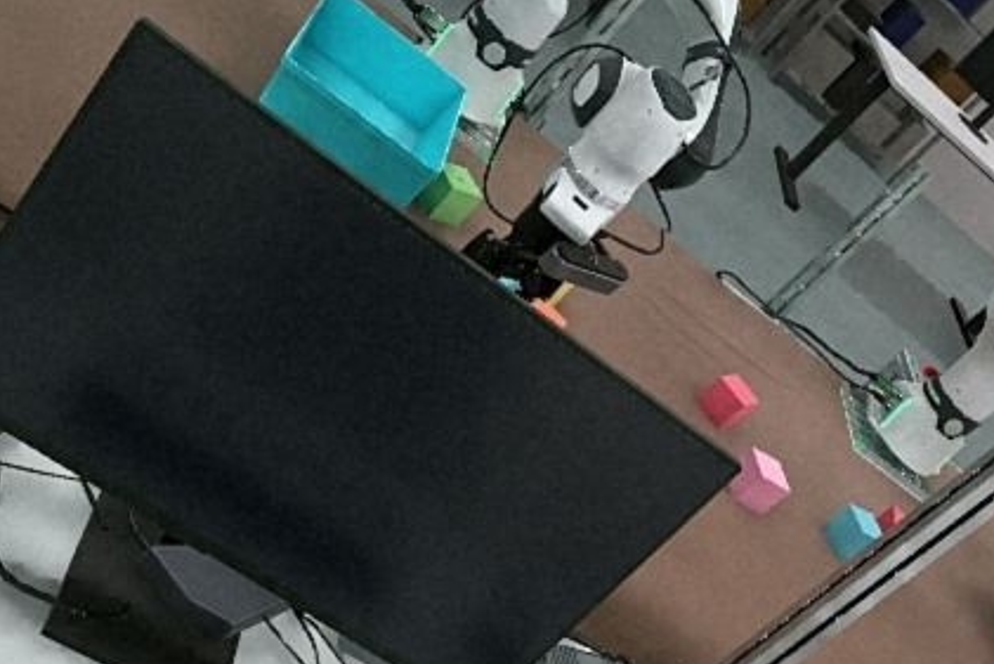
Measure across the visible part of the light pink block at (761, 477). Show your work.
Physical span ≈ 8.3 cm
Opposite edges: (746, 506), (773, 458)
Span in the image = sqrt((773 - 746)^2 + (506 - 458)^2) = 55 px
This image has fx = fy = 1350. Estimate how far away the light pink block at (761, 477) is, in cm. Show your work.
Depth = focal length * physical span / span in the image = 1350 * 8.3 / 55 = 203.7 cm
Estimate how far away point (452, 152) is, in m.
2.10
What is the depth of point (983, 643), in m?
2.25
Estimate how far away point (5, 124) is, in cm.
138.4
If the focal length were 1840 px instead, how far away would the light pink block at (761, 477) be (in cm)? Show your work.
Depth = focal length * physical span / span in the image = 1840 * 8.3 / 55 = 277.7 cm
